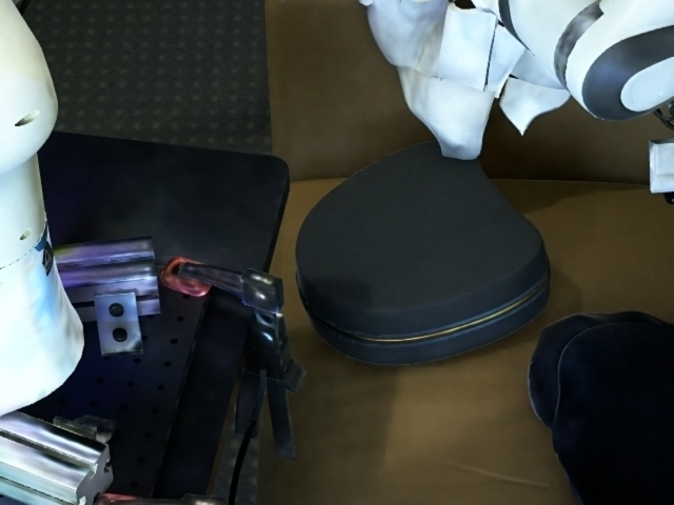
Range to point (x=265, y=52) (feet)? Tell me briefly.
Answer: Somewhere near 11.4 ft.
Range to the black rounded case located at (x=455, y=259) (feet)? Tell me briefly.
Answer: Somewhere near 7.9 ft.
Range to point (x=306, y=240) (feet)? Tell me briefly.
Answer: Somewhere near 8.0 ft.
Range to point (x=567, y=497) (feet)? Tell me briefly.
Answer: Somewhere near 7.6 ft.
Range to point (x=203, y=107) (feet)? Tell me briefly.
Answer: Somewhere near 11.1 ft.
